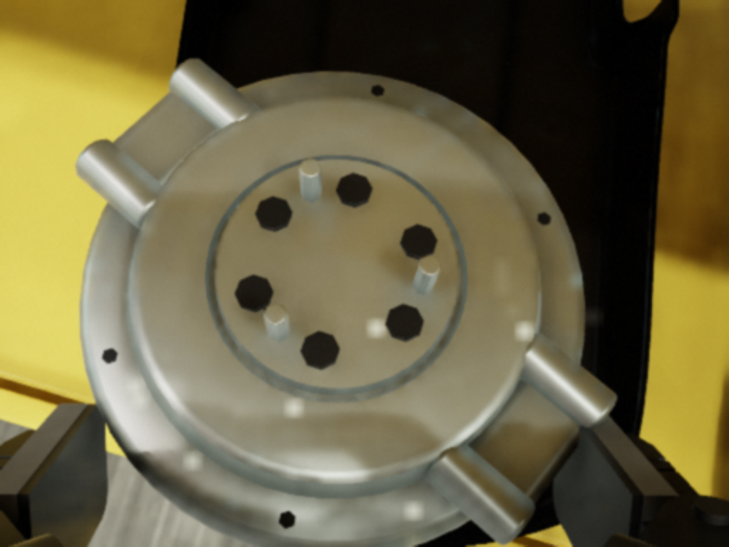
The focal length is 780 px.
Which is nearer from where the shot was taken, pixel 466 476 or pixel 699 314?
pixel 466 476

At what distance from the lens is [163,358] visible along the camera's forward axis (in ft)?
0.429

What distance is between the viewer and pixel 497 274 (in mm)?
139

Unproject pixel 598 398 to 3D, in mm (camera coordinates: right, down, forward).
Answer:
(40, 21, 133)

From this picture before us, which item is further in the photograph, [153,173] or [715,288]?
[715,288]

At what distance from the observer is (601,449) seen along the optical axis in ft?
0.410

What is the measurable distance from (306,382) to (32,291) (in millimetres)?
160

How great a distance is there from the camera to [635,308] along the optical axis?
0.221 m

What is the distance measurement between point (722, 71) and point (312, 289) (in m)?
0.230

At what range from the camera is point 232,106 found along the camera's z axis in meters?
0.148

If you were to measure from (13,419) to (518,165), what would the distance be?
0.580 ft

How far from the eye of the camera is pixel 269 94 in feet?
0.513

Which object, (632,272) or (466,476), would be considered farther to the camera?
(632,272)

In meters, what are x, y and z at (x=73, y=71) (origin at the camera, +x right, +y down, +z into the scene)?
(-0.103, -0.071, 0.276)

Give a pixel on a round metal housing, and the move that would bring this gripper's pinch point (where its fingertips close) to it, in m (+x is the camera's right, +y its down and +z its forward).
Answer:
(416,287), offset (0.015, -0.030, -0.019)

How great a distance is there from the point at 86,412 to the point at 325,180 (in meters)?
0.058

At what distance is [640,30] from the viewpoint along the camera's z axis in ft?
0.822

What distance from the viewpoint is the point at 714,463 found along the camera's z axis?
10.02 inches
